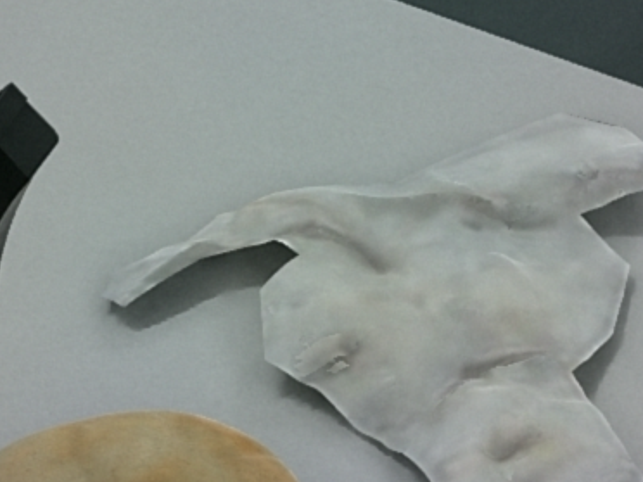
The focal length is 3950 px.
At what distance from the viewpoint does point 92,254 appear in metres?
1.163

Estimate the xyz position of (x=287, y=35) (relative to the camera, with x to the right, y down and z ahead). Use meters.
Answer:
(-0.011, -0.066, 1.263)

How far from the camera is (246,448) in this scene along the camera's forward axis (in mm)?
1037

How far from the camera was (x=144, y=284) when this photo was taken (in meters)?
1.130

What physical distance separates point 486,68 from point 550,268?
121 mm

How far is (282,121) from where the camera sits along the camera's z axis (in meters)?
1.223

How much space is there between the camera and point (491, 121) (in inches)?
48.26

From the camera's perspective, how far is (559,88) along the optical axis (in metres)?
1.242

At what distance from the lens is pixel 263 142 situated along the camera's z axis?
121.3 centimetres

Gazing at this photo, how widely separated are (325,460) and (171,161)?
0.151 m

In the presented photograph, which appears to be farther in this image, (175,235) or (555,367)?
(175,235)

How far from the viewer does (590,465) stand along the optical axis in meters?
1.064

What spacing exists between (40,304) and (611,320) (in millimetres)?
164

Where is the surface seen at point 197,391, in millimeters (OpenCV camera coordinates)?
(-35, 42, 1111)

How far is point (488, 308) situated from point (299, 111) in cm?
14.3

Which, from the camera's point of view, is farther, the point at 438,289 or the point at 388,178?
the point at 388,178
